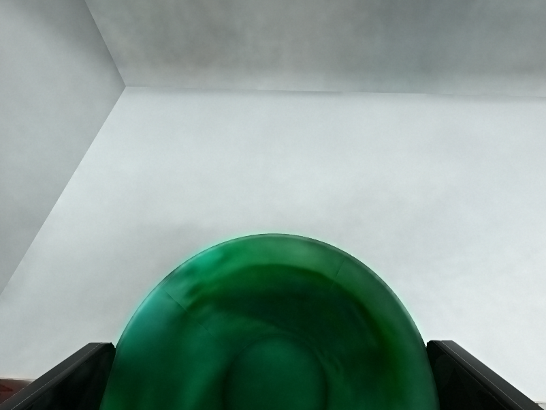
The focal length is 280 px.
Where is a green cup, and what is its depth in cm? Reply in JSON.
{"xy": [310, 372], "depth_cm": 13.7}
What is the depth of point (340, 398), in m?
0.117
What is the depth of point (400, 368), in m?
0.080
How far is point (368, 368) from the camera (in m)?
0.098
